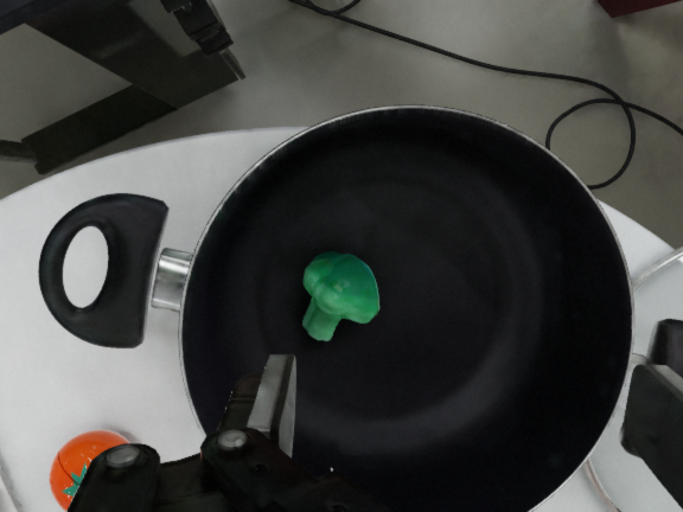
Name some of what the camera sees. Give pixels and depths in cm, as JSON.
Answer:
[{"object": "green toy broccoli", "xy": [340, 288], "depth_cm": 36.4}]

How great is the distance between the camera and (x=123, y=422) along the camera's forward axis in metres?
0.422

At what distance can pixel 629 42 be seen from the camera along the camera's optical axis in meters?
1.157

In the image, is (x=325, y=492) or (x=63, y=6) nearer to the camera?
(x=325, y=492)

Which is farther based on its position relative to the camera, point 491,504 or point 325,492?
point 491,504

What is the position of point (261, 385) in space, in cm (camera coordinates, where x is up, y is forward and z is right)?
(-2.9, 13.2, -1.8)

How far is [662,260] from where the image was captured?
41.9cm

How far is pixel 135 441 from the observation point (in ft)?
1.391

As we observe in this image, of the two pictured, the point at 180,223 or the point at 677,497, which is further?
the point at 180,223

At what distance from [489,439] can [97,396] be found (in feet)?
0.904

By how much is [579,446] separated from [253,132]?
280 millimetres

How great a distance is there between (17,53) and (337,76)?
59.6 cm

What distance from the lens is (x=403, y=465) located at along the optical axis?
415 millimetres

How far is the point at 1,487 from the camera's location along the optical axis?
0.410m

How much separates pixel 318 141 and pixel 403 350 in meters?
0.159

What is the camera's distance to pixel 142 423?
1.387 ft

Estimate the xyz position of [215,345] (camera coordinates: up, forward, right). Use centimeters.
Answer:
(-5.9, 38.8, -8.3)

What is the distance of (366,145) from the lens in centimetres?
39.2
